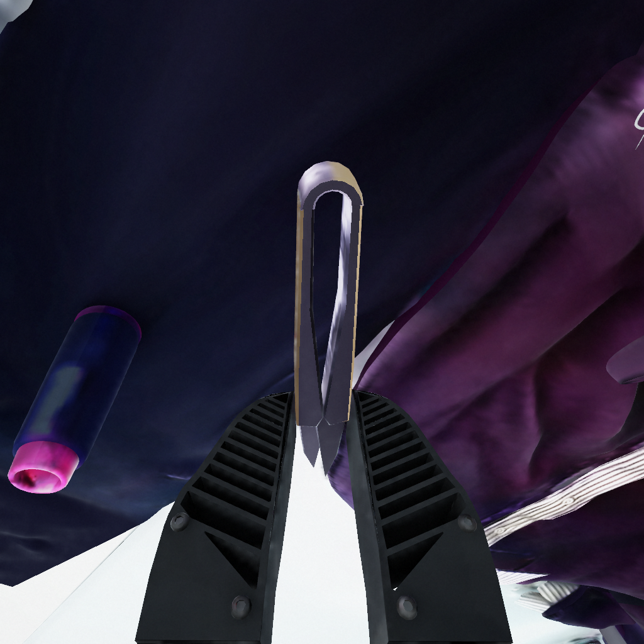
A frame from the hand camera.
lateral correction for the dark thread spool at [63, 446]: left
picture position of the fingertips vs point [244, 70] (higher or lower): lower
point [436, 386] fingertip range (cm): 19.2
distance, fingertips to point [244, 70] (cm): 15.3
